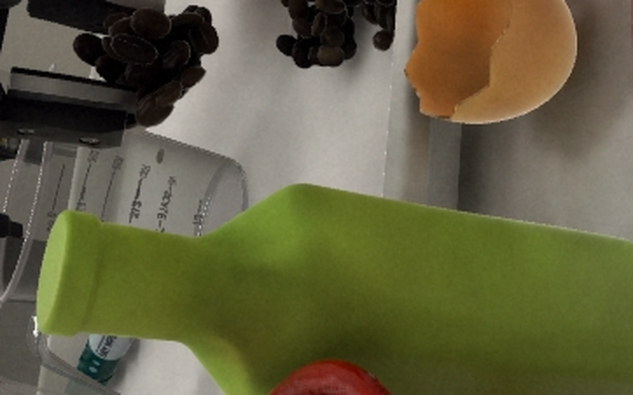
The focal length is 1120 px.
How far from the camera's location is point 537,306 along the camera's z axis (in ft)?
0.68

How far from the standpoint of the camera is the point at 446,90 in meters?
0.28

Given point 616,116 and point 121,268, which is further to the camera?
point 616,116

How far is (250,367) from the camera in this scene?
0.644 ft

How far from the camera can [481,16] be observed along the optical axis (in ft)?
0.94

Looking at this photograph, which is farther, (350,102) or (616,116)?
(350,102)

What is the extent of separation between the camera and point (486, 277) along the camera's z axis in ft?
0.68

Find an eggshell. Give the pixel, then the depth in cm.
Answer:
(500, 27), 28.7 cm

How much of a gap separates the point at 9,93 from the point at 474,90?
12.1 cm

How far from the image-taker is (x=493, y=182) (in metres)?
0.30

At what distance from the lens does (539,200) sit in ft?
0.91

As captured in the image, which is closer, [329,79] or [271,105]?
[329,79]

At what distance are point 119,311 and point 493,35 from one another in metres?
0.14

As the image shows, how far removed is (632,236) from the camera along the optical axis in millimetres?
241

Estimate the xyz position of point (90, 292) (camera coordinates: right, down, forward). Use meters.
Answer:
(-0.036, 0.015, 0.184)

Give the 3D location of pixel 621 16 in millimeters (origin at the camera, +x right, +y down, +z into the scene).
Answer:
(72, -43, 260)

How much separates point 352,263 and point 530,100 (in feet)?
0.28

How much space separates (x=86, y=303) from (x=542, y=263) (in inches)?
3.41
